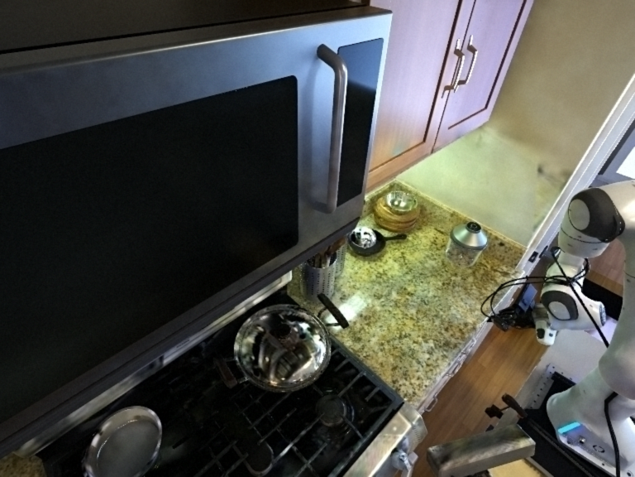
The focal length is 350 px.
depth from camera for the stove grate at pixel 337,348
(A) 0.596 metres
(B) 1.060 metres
B
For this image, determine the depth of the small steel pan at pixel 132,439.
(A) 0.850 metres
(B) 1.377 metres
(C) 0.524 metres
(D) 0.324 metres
A
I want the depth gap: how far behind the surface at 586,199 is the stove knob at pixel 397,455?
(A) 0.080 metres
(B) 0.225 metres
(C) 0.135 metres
C
